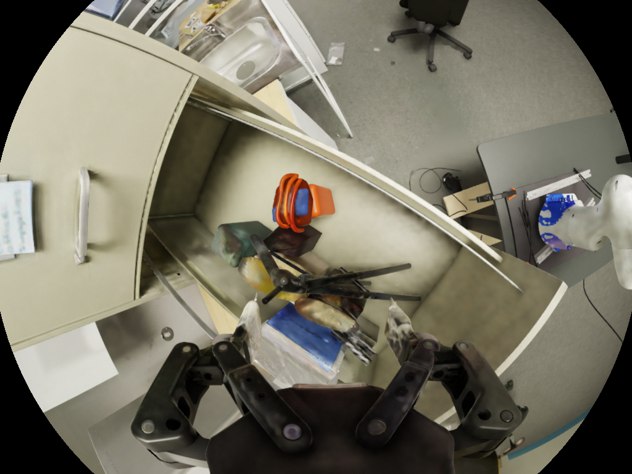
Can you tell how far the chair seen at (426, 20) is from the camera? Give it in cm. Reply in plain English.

The distance between the lens and the chair seen at (426, 20) is 70.4 centimeters.

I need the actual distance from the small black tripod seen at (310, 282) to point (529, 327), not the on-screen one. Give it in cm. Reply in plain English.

The distance from the small black tripod seen at (310, 282) to point (529, 327) is 24.9 centimeters.

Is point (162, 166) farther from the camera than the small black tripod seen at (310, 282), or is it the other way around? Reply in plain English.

Depth comparison of point (162, 166) and the small black tripod seen at (310, 282): the farther is point (162, 166).

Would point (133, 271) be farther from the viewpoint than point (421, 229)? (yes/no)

No.

